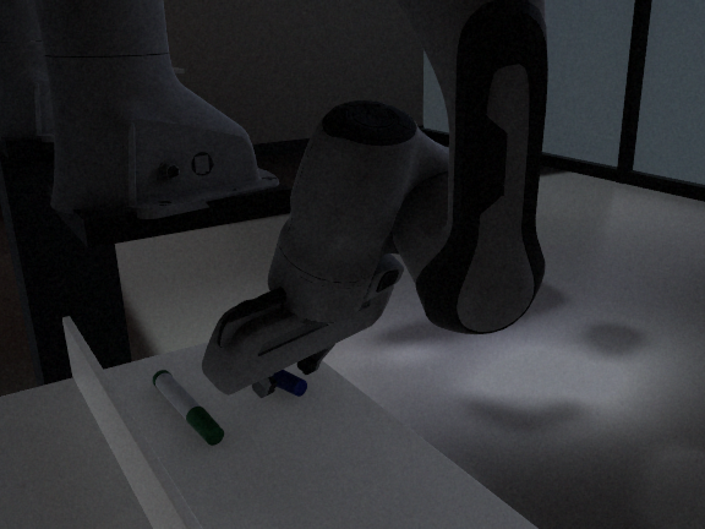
Input: Which lies at a shorter distance from the camera: the surface at (279, 348) or the surface at (42, 300)?
Output: The surface at (279, 348), by the look of it.
Input: between the green-capped marker at pixel (167, 386) and the surface at (453, 208) which is further from camera
Output: The farther one is the green-capped marker at pixel (167, 386).
Input: Estimate depth: the surface at (61, 11).
Output: The camera is 61.1 cm from the surface at (61, 11).
Input: How far does the camera sit from the surface at (376, 306)?
Output: Its depth is about 70.1 cm.
